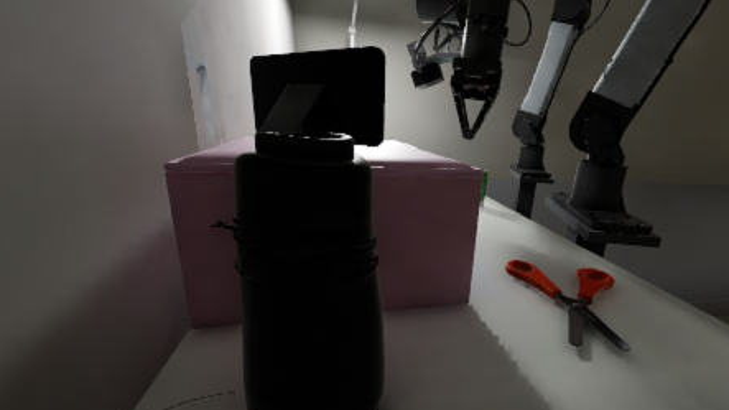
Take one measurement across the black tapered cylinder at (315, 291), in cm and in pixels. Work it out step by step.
Real span ≈ 4.7 cm
Edges: (240, 297), (379, 287)
Span in pixels = √((379 − 240)² + (297 − 287)²) = 139 px
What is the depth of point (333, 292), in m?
0.112
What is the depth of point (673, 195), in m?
1.604
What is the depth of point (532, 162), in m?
0.892
